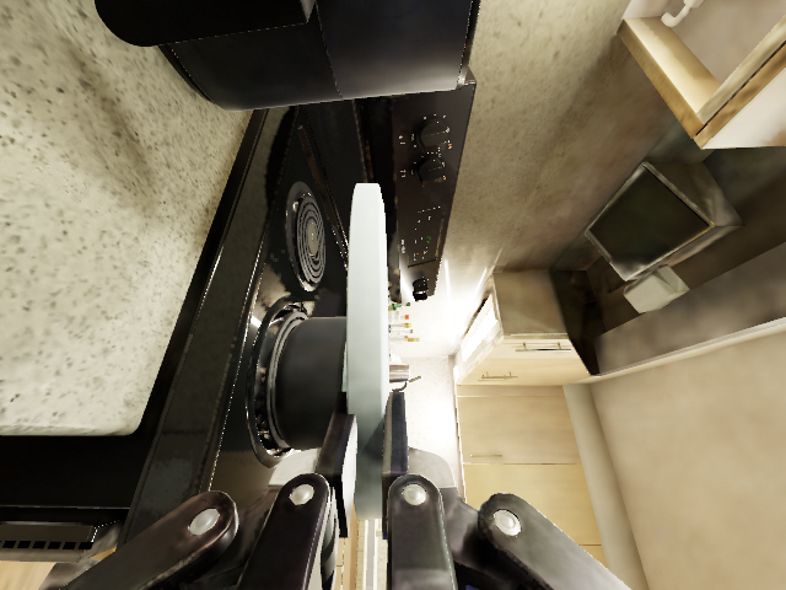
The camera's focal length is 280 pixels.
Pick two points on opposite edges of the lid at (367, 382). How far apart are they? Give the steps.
Actual size ≈ 14.0 cm
Endpoints: (367, 183), (367, 520)
Apparent size = 520 - 183 = 337 px
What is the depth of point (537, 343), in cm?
108.9
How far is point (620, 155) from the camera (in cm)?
68.0
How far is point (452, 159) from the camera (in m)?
0.556
